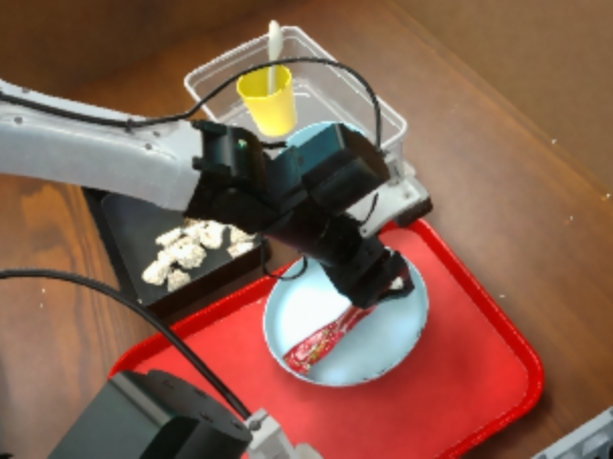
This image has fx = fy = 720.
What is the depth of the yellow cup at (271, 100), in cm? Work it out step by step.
Real size ≈ 6.5 cm
Opposite edges: (246, 105), (293, 97)
Size in the image = √((293 − 246)² + (105 − 97)²) = 48 px
Depth = focal length × real size / size in the image = 720 × 6.5 / 48 = 97.5 cm
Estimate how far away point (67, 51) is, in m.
1.19
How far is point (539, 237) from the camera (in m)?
0.86
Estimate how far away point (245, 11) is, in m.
1.31
